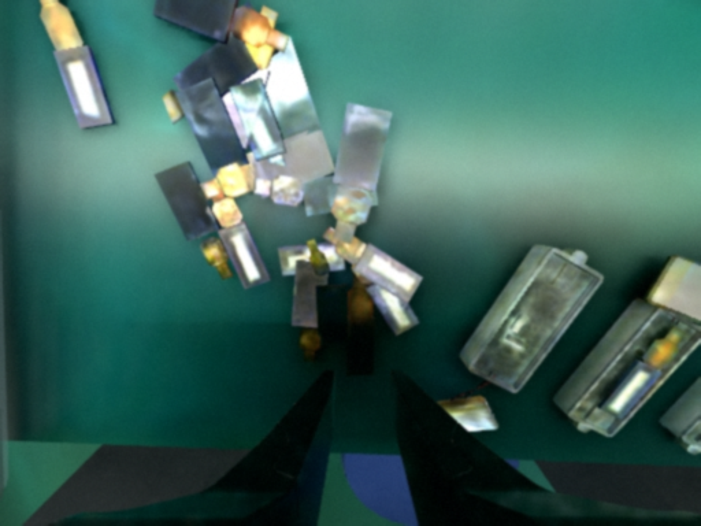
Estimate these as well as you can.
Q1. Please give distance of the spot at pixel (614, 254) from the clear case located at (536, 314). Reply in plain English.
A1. The spot at pixel (614, 254) and the clear case located at (536, 314) are 4.2 centimetres apart.

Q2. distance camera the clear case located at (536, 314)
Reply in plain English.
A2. From the lens, the clear case located at (536, 314) is about 11.0 centimetres away.

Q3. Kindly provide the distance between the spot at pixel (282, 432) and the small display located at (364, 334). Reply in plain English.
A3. The small display located at (364, 334) lies at a distance from the spot at pixel (282, 432) of about 5.6 centimetres.

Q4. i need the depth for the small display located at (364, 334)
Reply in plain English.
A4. The small display located at (364, 334) sits 11.8 centimetres from the camera.

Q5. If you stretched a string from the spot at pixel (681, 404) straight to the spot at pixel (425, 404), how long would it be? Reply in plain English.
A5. The Euclidean distance from the spot at pixel (681, 404) to the spot at pixel (425, 404) measures 14.1 centimetres.

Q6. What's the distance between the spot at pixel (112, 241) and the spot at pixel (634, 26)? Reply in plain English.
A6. The spot at pixel (112, 241) and the spot at pixel (634, 26) are 20.8 centimetres apart.

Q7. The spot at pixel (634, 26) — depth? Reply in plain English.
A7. From the viewpoint of this photo, the spot at pixel (634, 26) is 9.3 centimetres away.

